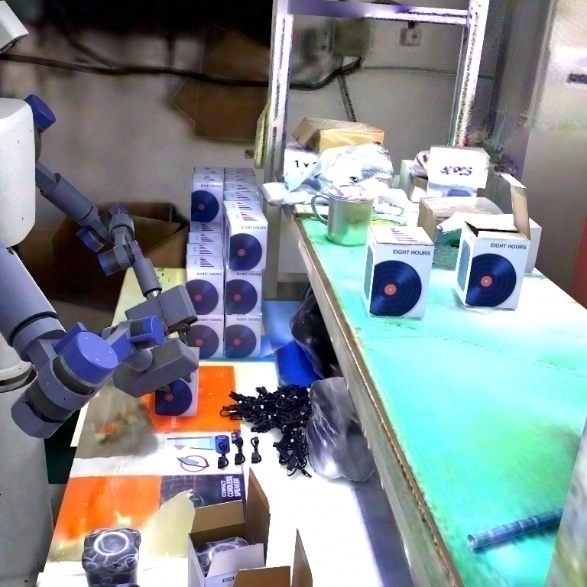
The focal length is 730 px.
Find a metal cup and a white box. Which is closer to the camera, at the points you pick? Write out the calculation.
Metal cup: at (350, 222), depth ≈ 148.1 cm
White box: at (386, 286), depth ≈ 115.2 cm
Compare the depths: 115.2 < 148.1
Closer: white box
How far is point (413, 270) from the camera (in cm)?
114.5
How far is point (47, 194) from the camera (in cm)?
190.6
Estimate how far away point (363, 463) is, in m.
1.398
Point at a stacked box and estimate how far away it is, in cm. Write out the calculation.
Location: (244, 230)
Opposite edges: (245, 270), (247, 211)
Apparent span = √((247 − 245)² + (270 − 211)²) = 59 px
Actual span ≈ 15.2 cm
Distance from the camera = focal length × actual span / apparent span = 730 × 15.2 / 59 = 188.1 cm
